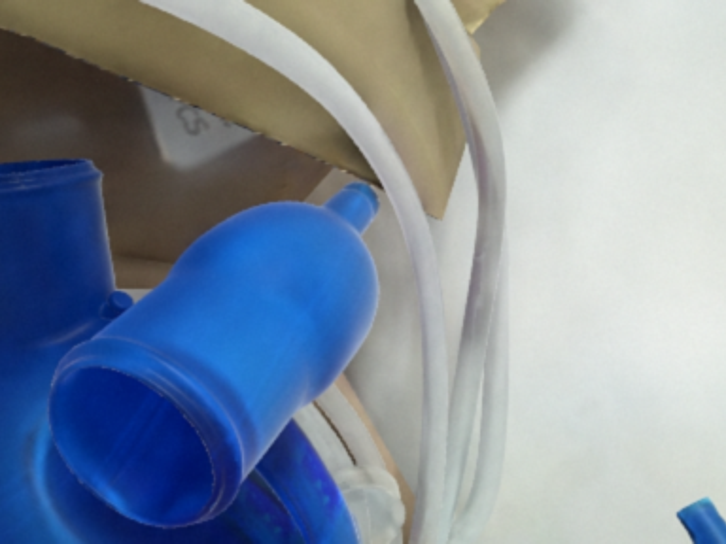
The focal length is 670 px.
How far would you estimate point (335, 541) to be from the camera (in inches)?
10.06

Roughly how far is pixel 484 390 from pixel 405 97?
0.19 m

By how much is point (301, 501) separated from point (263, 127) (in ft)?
0.55

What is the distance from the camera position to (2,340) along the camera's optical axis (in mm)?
249

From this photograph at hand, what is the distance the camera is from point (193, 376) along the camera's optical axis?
0.533 ft

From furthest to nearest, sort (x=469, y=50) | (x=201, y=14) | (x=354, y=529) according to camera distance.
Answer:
(x=469, y=50) → (x=354, y=529) → (x=201, y=14)

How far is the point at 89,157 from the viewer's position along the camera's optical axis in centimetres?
39.7

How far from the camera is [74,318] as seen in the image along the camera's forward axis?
0.831 ft

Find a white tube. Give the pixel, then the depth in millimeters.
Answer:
(433, 12), 380 millimeters

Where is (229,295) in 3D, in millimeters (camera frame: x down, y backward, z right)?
(7, -188, -37)

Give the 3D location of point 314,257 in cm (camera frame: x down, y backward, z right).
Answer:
(-0.4, -20.9, -1.5)

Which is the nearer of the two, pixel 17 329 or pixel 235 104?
pixel 17 329

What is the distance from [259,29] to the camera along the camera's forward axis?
25.9cm

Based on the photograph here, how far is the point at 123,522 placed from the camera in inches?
9.27

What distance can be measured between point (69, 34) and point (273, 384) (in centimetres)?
15.6

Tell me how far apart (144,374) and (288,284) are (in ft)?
0.17

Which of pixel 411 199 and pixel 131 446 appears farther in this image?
pixel 411 199

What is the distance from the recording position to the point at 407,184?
382mm
